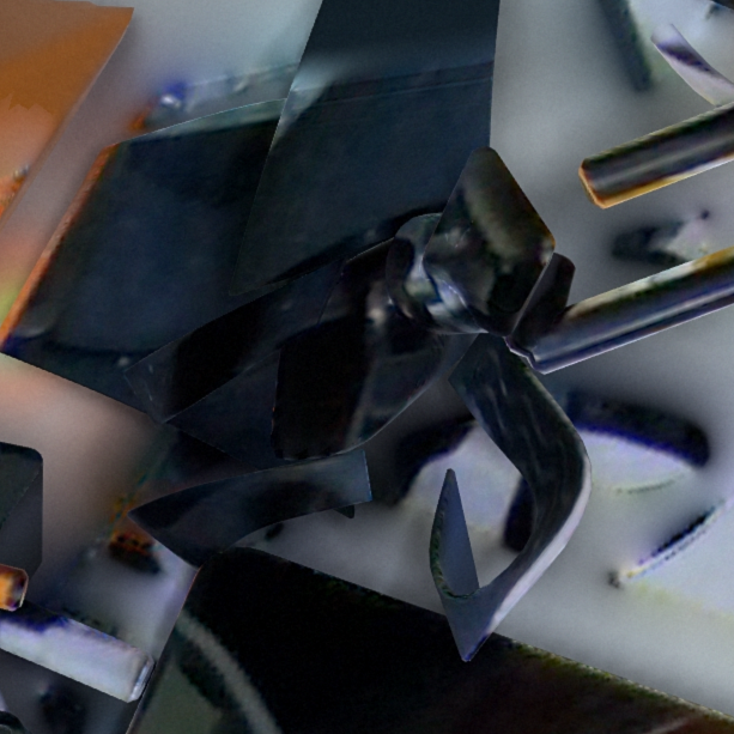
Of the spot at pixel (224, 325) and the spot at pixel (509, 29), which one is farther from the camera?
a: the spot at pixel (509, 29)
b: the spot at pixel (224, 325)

a

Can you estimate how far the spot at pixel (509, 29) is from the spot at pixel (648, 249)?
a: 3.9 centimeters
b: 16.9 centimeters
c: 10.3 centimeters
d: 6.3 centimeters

d

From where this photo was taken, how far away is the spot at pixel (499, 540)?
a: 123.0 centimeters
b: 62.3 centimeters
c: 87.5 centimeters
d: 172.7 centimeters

b

